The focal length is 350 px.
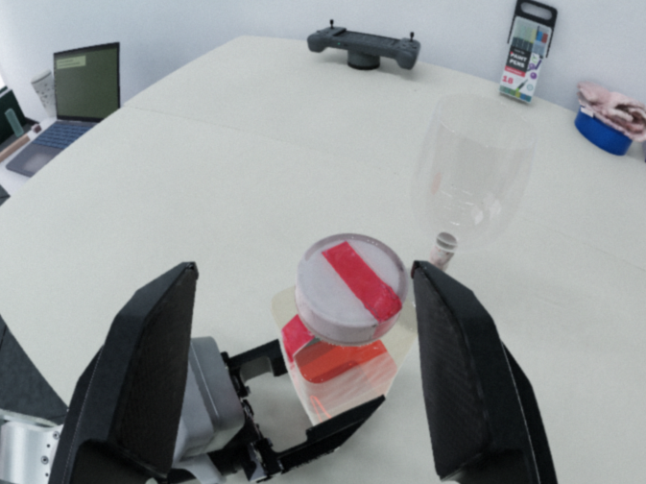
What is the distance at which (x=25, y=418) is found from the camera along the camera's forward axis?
142 mm

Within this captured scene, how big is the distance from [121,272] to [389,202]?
11.48 inches

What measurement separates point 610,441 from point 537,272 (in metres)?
0.183

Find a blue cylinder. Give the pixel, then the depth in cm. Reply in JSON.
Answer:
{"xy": [588, 130], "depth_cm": 46.4}

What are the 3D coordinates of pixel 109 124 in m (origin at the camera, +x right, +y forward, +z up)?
(-0.376, 0.515, 0.207)

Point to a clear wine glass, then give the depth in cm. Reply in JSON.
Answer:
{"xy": [453, 201], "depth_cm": 16.8}

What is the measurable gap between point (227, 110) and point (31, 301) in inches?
15.42

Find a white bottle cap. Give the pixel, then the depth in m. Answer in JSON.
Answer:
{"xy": [334, 290], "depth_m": 0.112}

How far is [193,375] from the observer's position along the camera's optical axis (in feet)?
0.380

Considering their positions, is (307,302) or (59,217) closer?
(307,302)

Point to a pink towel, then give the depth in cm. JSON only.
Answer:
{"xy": [637, 119], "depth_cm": 41.3}

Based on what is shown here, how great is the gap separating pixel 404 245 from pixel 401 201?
6.2 centimetres

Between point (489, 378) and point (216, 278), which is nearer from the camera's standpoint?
point (489, 378)

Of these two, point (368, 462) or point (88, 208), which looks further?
point (88, 208)

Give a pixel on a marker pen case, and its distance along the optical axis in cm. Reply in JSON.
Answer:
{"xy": [519, 58], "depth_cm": 49.4}

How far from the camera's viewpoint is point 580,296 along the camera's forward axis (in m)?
0.287

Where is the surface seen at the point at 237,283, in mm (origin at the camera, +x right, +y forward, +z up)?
(-77, 308, -38)

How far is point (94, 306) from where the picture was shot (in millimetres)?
288

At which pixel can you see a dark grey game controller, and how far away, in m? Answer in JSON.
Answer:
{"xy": [373, 46], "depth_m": 0.549}

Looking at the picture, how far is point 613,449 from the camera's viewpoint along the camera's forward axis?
0.614 ft

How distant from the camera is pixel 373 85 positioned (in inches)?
21.91

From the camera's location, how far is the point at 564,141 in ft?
1.522

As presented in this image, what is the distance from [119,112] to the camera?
540mm
